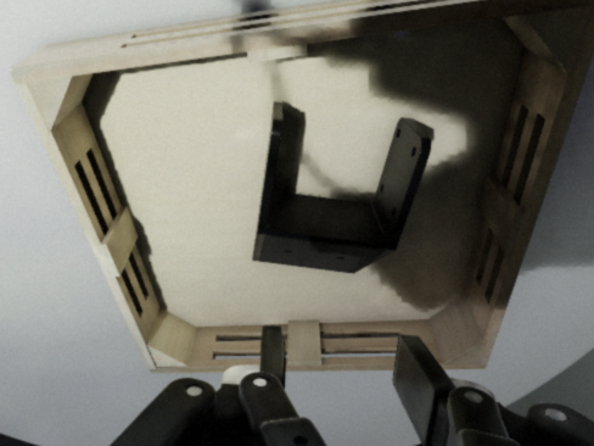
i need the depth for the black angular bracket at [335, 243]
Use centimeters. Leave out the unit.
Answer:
28.0
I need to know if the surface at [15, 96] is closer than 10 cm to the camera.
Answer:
No
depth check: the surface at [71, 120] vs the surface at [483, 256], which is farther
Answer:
surface at [483, 256]
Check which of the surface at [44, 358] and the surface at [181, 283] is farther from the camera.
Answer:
surface at [44, 358]
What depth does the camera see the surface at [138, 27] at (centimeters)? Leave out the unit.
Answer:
26.6
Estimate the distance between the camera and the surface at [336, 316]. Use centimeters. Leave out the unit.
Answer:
41.4
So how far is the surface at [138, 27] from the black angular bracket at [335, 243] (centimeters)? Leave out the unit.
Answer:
18.2
